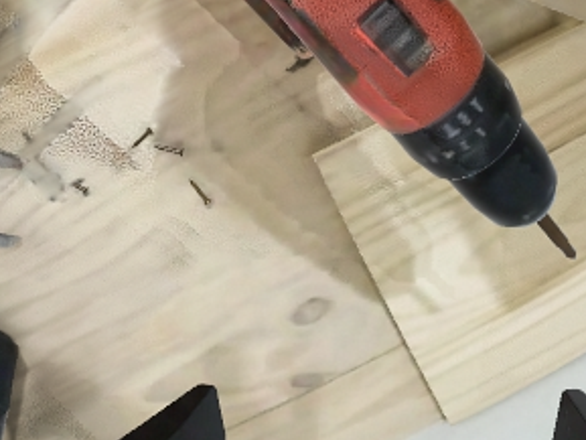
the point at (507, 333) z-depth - 59.5 centimeters
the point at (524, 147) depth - 25.7 centimeters
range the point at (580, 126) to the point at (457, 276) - 16.1 centimeters
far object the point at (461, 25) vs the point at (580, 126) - the point at (580, 126)
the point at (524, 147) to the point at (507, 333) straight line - 37.9 centimeters
